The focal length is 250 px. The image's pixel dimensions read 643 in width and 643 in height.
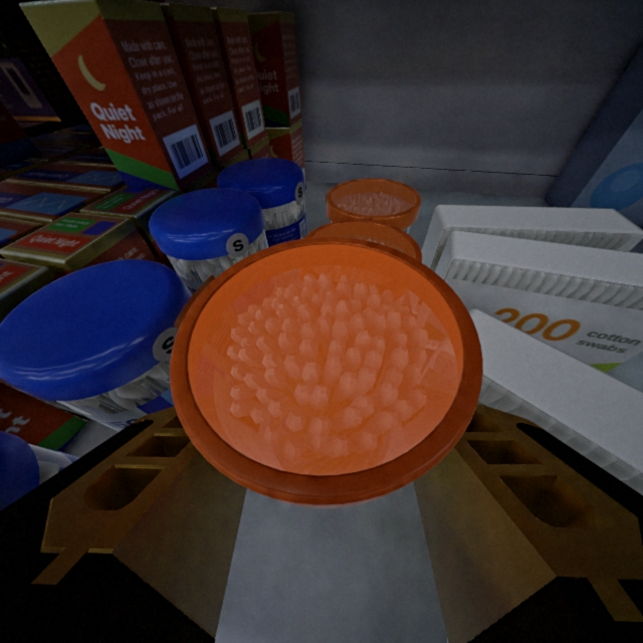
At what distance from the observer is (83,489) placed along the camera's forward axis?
0.045 m

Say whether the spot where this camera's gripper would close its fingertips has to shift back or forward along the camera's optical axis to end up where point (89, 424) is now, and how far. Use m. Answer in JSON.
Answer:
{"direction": "forward", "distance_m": 0.061}

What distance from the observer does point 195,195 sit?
6.64 inches

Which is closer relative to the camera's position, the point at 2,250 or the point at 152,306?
the point at 152,306

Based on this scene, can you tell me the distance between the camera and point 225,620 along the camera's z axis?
0.334 ft

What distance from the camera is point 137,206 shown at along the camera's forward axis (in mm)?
163

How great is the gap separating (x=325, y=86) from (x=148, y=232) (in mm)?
306

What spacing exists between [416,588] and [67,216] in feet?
0.910

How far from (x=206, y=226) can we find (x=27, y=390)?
0.102 meters

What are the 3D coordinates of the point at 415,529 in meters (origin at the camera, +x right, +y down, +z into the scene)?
(0.045, 0.100, 0.118)

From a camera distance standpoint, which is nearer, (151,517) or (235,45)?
(151,517)

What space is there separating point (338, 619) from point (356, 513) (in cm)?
3.6

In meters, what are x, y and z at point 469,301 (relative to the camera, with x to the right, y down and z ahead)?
(0.085, -0.011, 0.140)

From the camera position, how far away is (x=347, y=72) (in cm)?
29.8

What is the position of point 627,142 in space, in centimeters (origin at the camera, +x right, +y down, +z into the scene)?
(29.2, -17.1, 23.4)

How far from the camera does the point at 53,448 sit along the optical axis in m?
0.140

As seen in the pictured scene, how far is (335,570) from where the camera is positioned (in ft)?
0.361

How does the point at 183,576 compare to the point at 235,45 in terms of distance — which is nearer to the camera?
the point at 183,576

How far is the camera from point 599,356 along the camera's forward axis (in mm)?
139

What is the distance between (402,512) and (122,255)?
0.215m

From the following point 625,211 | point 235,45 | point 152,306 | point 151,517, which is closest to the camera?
point 151,517

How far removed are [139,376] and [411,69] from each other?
1.319 ft

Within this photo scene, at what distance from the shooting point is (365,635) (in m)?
0.098

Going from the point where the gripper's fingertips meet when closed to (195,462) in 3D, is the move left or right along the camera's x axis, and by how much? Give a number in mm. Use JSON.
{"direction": "left", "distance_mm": 30}

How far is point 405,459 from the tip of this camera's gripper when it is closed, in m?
0.059

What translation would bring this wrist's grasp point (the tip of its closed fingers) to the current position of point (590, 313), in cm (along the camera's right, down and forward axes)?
(13.2, -3.2, 2.7)

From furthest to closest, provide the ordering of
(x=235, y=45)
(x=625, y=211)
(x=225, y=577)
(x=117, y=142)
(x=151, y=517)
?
1. (x=625, y=211)
2. (x=235, y=45)
3. (x=117, y=142)
4. (x=225, y=577)
5. (x=151, y=517)
